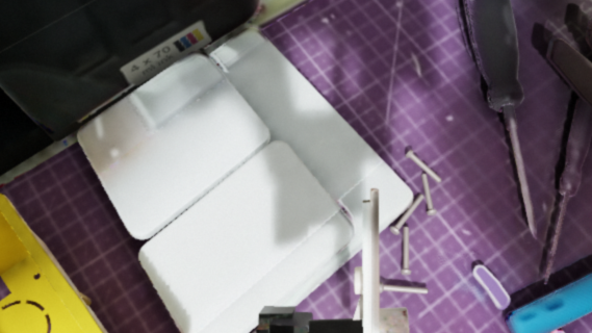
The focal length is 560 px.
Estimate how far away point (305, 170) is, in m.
0.242
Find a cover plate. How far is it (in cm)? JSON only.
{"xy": [243, 271], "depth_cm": 22.4}
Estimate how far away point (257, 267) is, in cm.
22.5
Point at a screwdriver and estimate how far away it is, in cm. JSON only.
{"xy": [491, 27], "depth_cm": 26.4}
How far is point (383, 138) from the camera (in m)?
0.262
